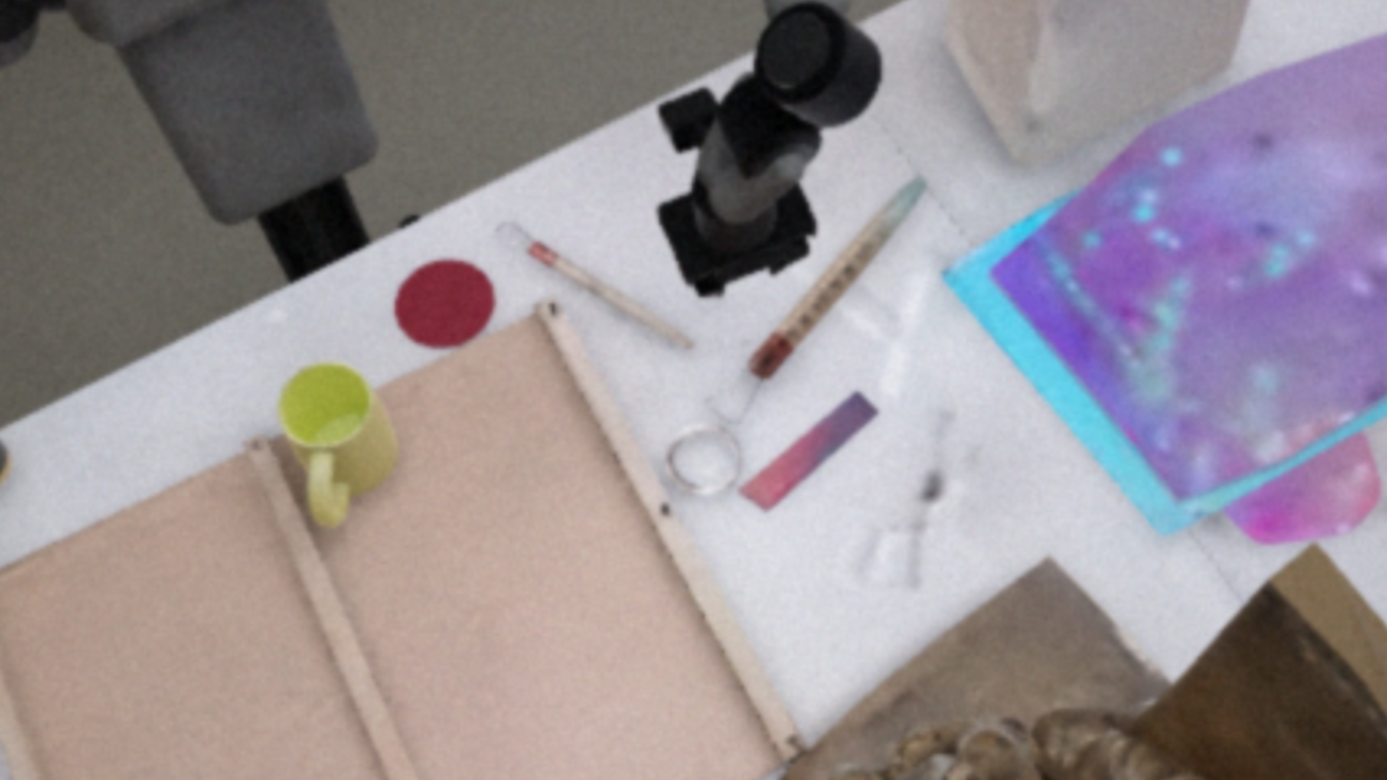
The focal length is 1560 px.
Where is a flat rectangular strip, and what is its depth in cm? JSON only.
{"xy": [837, 435], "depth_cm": 128.4}
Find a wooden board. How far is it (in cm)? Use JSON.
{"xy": [347, 690], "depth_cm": 124.1}
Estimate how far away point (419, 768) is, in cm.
121.1
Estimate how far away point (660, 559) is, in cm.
125.6
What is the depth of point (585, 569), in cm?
126.0
